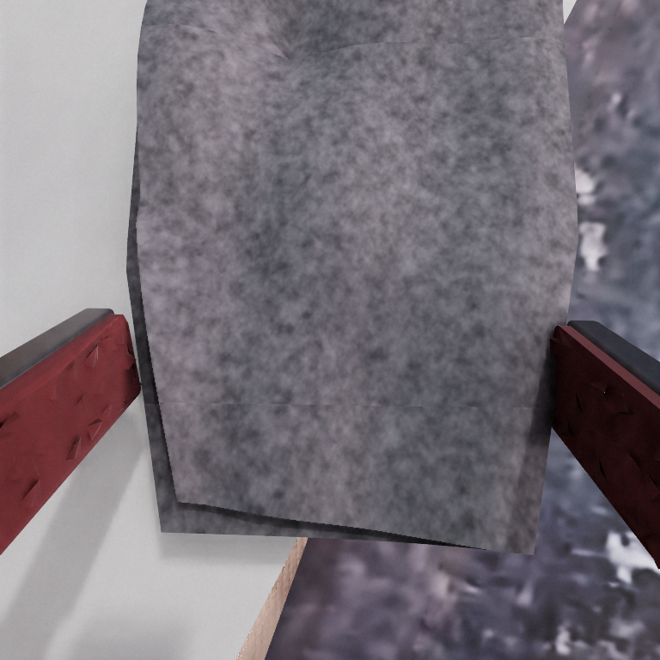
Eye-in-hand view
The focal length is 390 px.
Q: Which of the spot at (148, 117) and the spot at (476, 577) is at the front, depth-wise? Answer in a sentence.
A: The closer one is the spot at (148, 117).
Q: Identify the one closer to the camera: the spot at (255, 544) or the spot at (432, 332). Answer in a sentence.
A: The closer one is the spot at (432, 332).
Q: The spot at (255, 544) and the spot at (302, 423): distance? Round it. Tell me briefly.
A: roughly 5 centimetres
